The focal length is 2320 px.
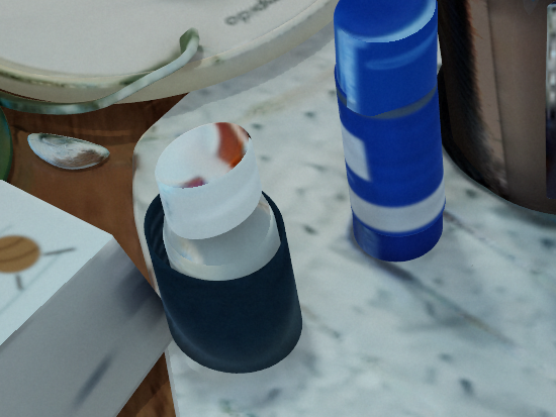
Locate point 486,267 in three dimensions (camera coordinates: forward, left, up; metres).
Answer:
(0.642, -0.058, -0.016)

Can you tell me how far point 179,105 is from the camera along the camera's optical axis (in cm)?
69.7

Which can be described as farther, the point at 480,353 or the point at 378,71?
the point at 480,353

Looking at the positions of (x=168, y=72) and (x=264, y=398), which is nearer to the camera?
(x=264, y=398)

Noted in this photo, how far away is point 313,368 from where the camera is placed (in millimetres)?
625

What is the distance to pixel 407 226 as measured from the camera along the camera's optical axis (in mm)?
633

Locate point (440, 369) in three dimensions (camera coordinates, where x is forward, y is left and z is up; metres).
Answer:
(0.620, -0.043, -0.043)

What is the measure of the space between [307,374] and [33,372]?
0.242 ft

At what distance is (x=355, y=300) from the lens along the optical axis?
25.17 inches

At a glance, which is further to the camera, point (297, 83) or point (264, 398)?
point (297, 83)

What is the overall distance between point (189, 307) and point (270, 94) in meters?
0.111

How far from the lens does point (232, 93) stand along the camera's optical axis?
0.698m

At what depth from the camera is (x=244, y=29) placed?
69.8 cm

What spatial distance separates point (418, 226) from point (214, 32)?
10.4 cm

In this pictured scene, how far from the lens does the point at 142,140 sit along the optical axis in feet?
2.261

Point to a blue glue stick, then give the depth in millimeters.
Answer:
[396, 199], 623 millimeters

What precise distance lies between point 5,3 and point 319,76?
0.102 metres

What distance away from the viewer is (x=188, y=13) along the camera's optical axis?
70.7cm
